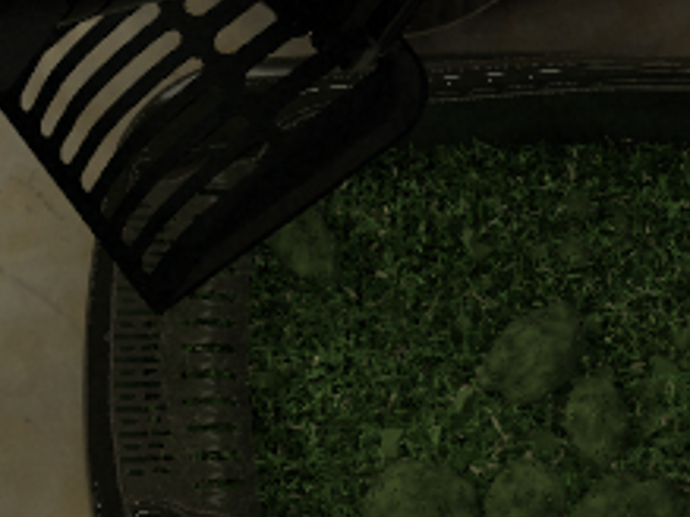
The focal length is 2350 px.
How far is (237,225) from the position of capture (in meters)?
0.71

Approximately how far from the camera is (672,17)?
43.75 inches

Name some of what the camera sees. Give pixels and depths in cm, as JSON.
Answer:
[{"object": "slotted litter scoop", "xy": [335, 152], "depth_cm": 70.5}]

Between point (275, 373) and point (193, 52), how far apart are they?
34.8cm

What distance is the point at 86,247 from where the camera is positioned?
1073 millimetres

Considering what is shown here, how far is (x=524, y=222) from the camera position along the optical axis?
1.07 metres

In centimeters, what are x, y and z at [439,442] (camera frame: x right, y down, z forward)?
(4.1, 8.0, 102.5)

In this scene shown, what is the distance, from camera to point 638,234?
1067mm

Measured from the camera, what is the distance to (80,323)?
1.06 m

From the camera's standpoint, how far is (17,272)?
1.07 metres

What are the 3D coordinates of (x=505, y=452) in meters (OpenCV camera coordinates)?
(0.070, 0.085, 1.031)

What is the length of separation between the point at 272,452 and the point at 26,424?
0.11 meters

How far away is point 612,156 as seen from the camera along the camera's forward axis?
1.07 m
